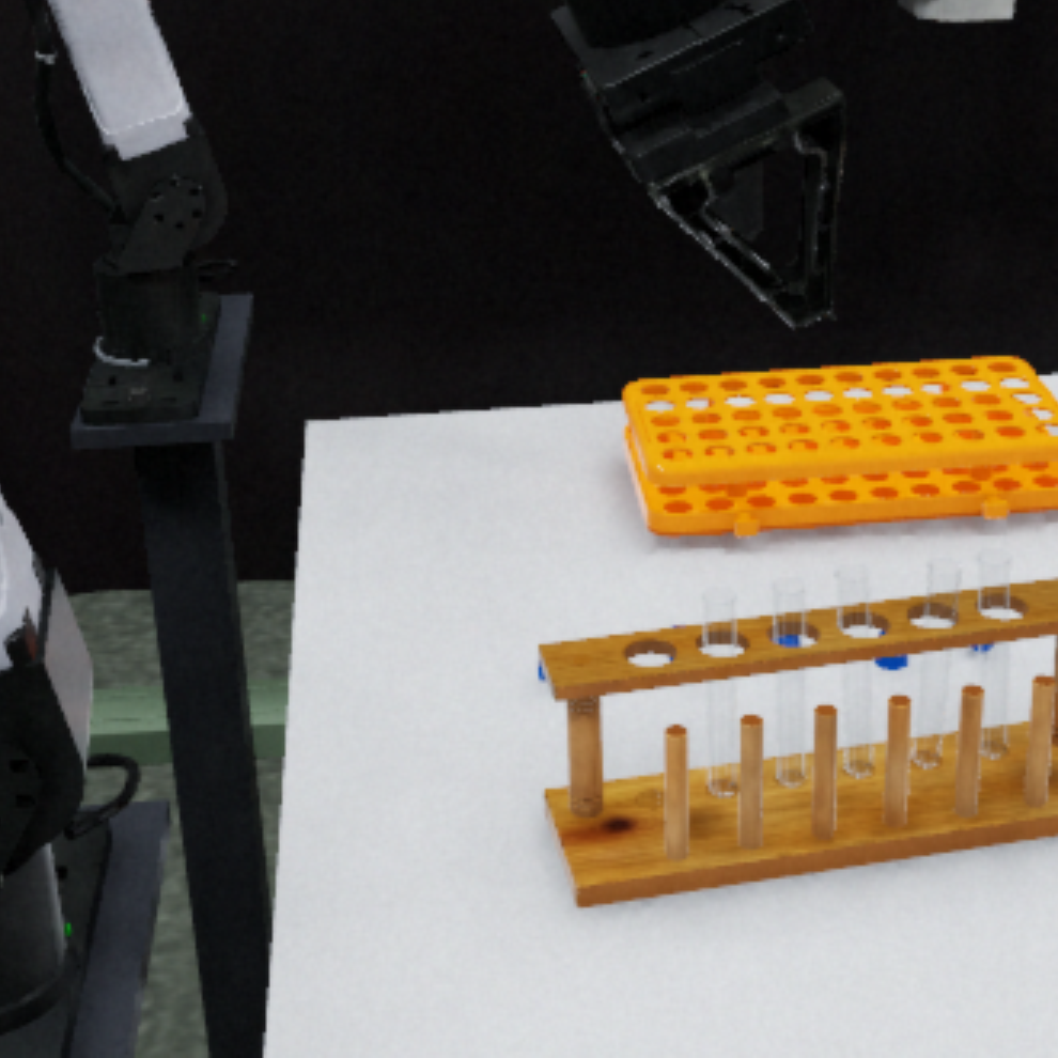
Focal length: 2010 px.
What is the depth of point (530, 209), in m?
2.16
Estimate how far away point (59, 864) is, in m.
0.78
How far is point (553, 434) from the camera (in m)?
1.20
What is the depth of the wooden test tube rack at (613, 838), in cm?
80.2
